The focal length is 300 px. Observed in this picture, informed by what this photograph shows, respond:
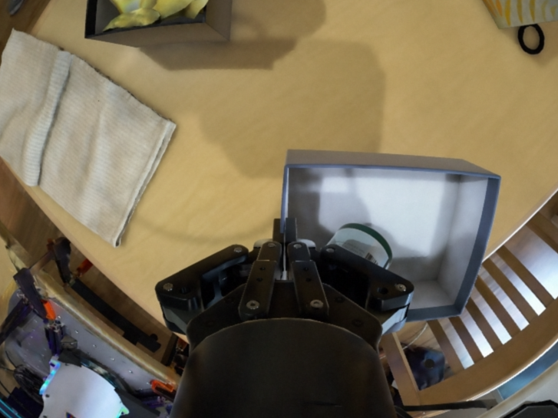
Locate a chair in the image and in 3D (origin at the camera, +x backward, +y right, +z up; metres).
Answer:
(492, 368), at (-0.416, 0.397, -0.302)

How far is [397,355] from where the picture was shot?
0.555m

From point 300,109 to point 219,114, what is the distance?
0.095 metres

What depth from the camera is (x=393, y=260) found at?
261 mm

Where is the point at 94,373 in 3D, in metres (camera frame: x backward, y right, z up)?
(-0.421, -0.333, -0.297)

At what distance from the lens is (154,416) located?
1.510 ft

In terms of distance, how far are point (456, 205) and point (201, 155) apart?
287 mm

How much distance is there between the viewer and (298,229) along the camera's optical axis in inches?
9.96

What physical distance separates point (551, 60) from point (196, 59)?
50.1 cm

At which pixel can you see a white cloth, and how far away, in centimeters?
[61,111], 33.1 centimeters

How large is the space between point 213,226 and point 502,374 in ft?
1.871

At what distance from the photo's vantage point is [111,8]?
0.233 m

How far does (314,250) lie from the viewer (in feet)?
0.591

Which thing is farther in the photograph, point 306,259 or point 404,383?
point 404,383

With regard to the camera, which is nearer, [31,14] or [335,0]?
[335,0]

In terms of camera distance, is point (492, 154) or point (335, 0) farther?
point (492, 154)

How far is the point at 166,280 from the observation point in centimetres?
14.2

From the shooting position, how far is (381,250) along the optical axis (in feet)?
0.692

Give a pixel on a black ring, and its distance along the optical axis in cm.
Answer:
[542,35], 26.2 cm

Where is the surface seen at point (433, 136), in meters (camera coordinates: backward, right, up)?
(-0.340, 0.193, 0.090)
